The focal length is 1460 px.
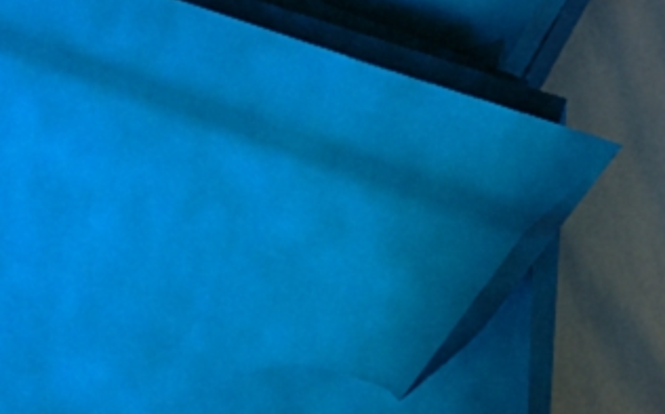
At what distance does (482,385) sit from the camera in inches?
3.44

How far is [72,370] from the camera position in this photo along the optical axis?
0.099 meters

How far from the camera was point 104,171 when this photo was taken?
94 millimetres

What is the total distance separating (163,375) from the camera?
0.096 m

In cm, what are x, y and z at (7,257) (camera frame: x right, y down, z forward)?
(-2.2, 0.3, 9.9)

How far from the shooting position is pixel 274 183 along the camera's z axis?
0.291ft

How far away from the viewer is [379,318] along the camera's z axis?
88mm

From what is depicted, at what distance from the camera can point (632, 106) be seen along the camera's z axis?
136 millimetres

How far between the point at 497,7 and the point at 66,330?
36mm

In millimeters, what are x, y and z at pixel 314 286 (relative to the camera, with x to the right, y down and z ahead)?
(-1, 5, 89)

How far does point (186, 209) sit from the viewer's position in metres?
0.092

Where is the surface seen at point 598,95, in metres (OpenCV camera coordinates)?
(0.025, -0.010, 0.136)

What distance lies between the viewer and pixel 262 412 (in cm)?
9.2
